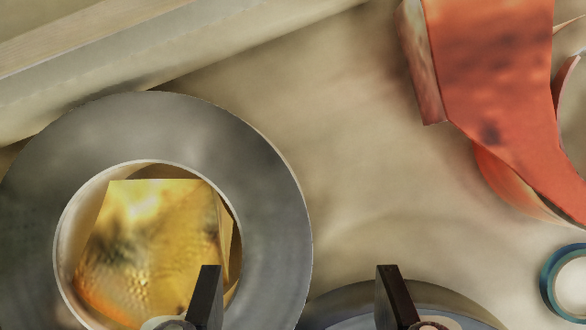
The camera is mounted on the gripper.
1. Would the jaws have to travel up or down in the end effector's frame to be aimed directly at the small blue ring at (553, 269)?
Move down.
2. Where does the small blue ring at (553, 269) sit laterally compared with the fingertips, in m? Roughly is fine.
It's 0.12 meters to the right.
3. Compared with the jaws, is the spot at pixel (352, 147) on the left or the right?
My answer: right.
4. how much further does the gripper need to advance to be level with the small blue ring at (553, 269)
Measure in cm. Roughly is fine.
Around 8 centimeters to go.
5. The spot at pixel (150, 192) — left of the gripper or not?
Yes.
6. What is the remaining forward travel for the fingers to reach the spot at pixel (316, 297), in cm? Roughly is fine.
Roughly 8 centimeters ahead of the tips.
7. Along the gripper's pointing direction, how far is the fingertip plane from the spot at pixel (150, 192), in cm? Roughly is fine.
4 centimeters ahead.
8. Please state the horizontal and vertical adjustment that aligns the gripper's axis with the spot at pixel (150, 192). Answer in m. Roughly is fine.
Move the gripper 0.06 meters to the left and 0.02 meters up.
